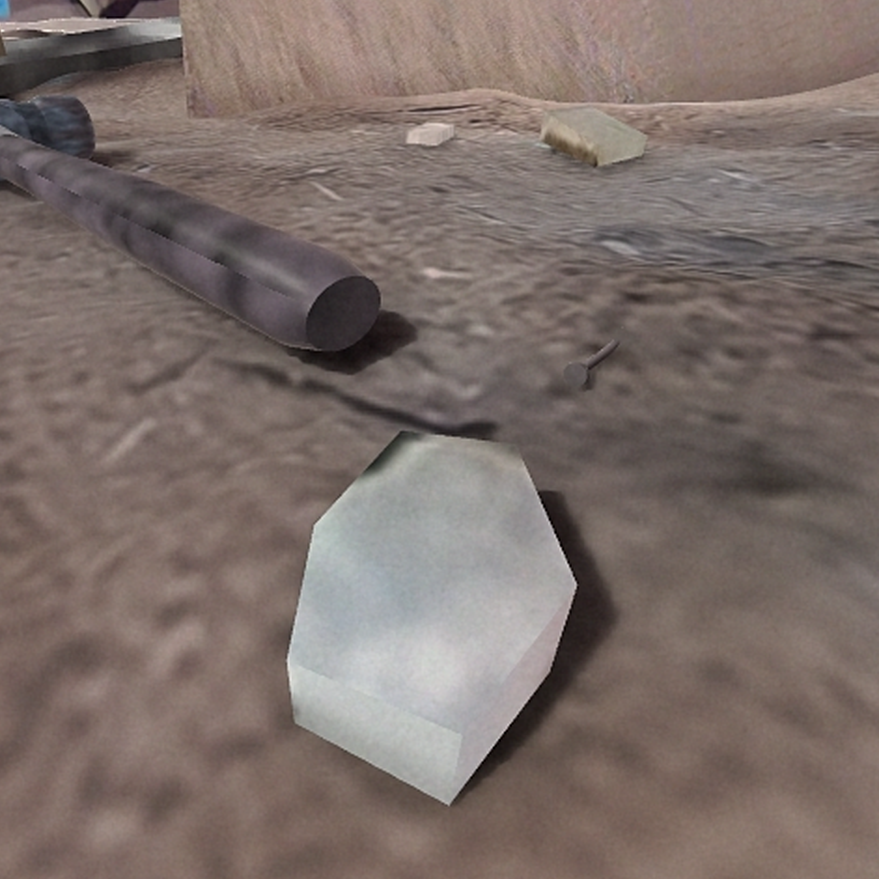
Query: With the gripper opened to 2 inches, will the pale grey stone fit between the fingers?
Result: Yes.
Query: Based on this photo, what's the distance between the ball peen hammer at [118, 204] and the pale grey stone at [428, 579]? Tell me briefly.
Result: roughly 5.9 inches
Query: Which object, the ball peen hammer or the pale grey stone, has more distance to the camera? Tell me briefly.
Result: The ball peen hammer, by depth.
